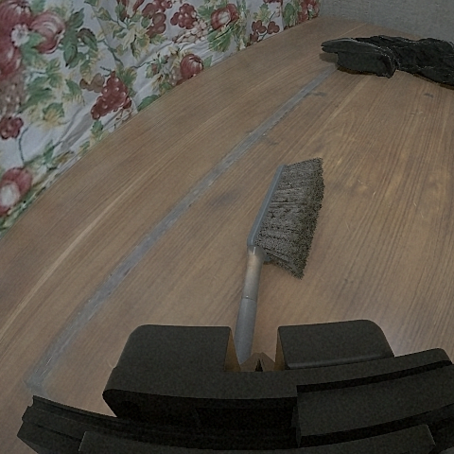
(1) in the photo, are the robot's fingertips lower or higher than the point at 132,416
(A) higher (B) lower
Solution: A
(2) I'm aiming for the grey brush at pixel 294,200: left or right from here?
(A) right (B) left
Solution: A
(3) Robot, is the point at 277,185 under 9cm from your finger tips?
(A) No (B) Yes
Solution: A
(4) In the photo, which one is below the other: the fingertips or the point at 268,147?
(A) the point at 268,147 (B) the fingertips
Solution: B
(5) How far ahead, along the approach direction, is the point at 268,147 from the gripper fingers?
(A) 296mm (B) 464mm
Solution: A
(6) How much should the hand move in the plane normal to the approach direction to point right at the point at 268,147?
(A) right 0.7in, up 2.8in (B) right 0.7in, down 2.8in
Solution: A
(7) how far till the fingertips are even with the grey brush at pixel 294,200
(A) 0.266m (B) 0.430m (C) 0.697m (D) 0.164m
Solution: D
